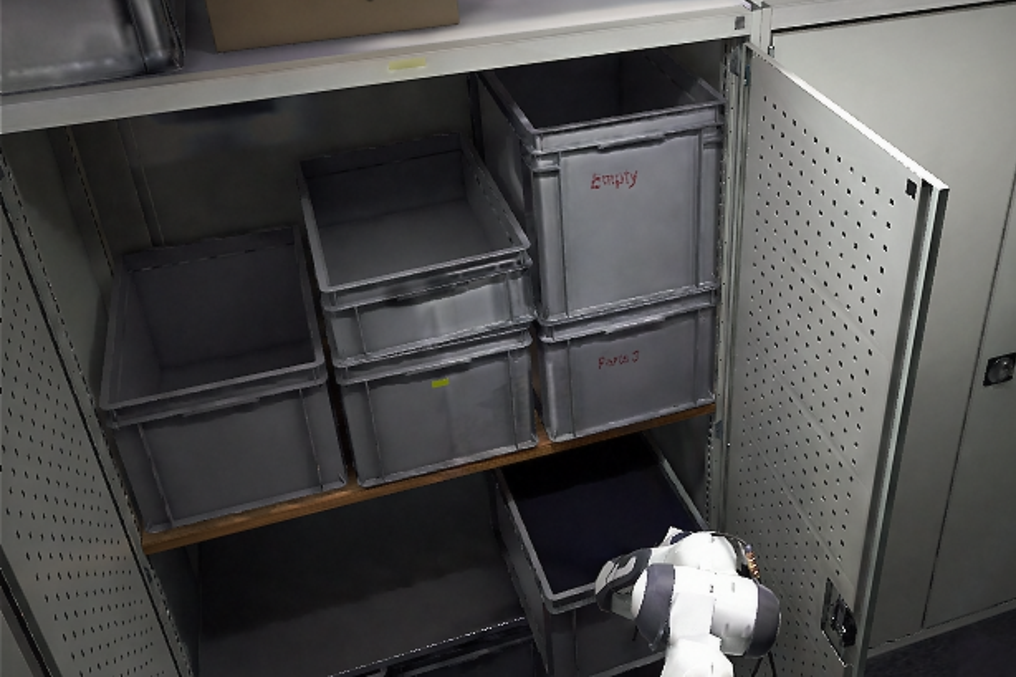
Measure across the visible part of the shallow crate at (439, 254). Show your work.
True span: about 39.6 cm
Opposite edges: (314, 263), (516, 219)
Span in pixels = sqrt((516 - 314)^2 + (263 - 219)^2) = 207 px
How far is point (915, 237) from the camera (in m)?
1.459
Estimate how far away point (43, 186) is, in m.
1.973
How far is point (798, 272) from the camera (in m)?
1.828
